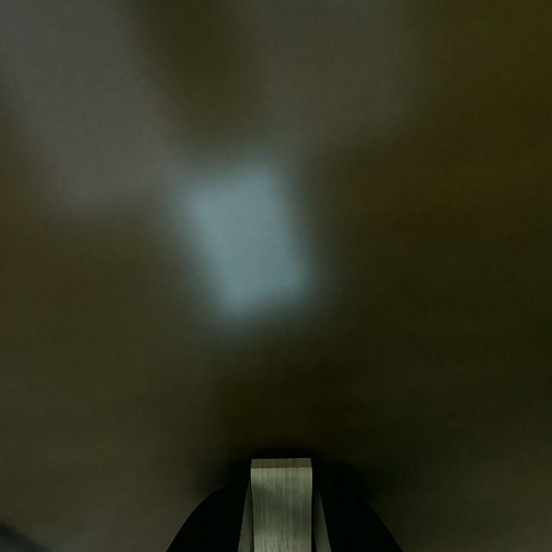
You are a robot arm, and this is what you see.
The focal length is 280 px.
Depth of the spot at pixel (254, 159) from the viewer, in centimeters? 6.5 centimetres
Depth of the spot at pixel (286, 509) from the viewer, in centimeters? 9.0 centimetres
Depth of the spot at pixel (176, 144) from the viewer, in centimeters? 6.4 centimetres
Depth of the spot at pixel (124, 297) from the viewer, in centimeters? 7.6 centimetres
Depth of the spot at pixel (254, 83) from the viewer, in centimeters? 6.0 centimetres
